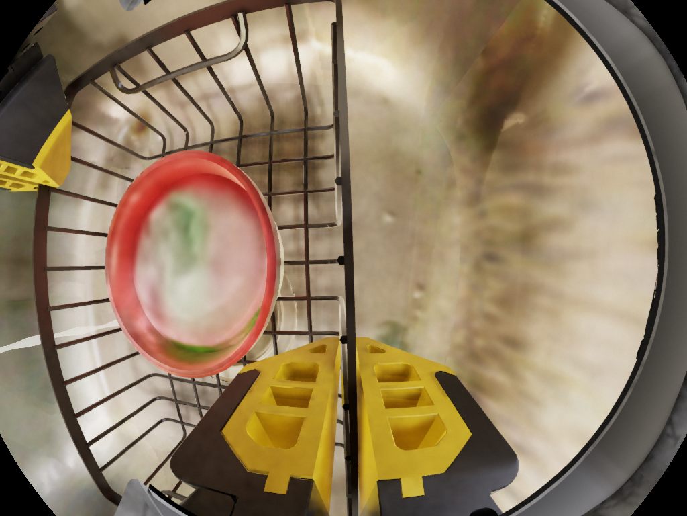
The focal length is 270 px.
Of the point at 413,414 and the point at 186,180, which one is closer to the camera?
the point at 413,414

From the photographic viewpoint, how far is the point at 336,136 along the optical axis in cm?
8.4

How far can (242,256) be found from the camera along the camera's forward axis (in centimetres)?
12.9

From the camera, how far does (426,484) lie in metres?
0.029

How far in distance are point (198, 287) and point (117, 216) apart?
67 millimetres

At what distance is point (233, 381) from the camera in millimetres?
58

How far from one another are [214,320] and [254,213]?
6.1 centimetres

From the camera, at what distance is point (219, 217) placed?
0.426ft

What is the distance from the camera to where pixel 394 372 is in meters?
0.072

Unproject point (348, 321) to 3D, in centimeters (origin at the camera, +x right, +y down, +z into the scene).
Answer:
(0.1, 1.5, 6.3)

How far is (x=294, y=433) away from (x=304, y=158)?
142 mm

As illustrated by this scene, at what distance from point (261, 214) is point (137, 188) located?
0.281 feet

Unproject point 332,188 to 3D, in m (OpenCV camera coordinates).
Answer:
(-0.006, -0.040, 0.150)

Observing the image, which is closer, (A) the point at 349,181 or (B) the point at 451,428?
(B) the point at 451,428

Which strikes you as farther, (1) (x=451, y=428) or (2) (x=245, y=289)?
(2) (x=245, y=289)

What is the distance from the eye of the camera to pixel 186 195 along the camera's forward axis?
0.431ft

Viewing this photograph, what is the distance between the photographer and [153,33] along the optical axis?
6.8 cm
